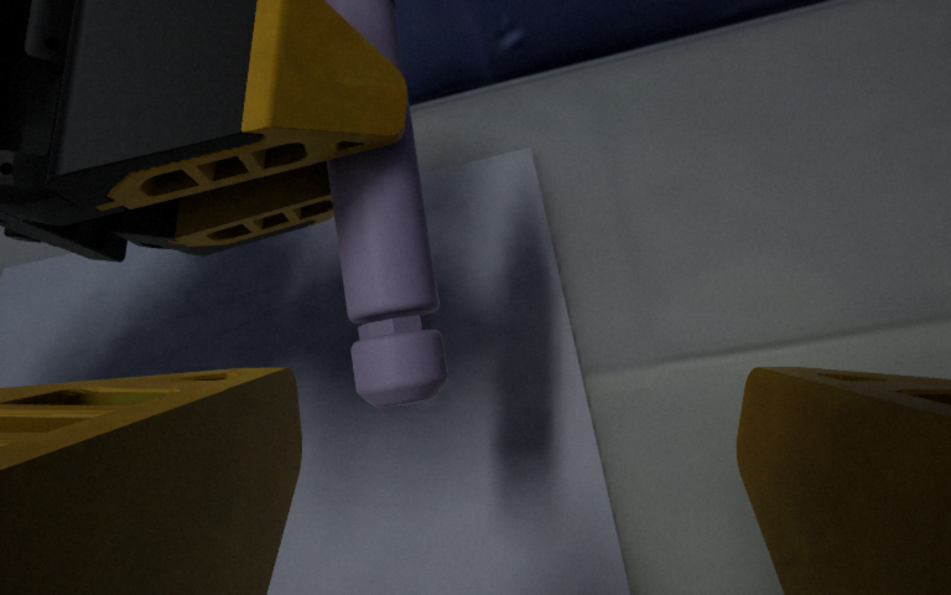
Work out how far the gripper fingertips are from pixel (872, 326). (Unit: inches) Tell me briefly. I'd put it at 7.8 inches.
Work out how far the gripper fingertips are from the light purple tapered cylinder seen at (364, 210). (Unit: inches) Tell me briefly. I'd put it at 3.2 inches.
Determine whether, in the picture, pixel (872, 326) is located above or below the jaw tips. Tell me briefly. In the picture, pixel (872, 326) is above the jaw tips.
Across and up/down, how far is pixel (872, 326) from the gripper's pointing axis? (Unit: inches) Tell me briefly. Shift 5.1 inches right and 2.1 inches down.
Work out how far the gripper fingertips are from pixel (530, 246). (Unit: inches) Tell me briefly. I'd put it at 8.2 inches.
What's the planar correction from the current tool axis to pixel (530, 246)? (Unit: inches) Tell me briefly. Go 0.7 inches right and 1.7 inches down.
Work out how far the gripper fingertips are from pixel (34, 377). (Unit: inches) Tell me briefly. I'd put it at 12.4 inches.
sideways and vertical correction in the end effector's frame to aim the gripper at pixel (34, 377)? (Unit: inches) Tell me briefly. You'd move 8.2 inches left and 4.3 inches down.
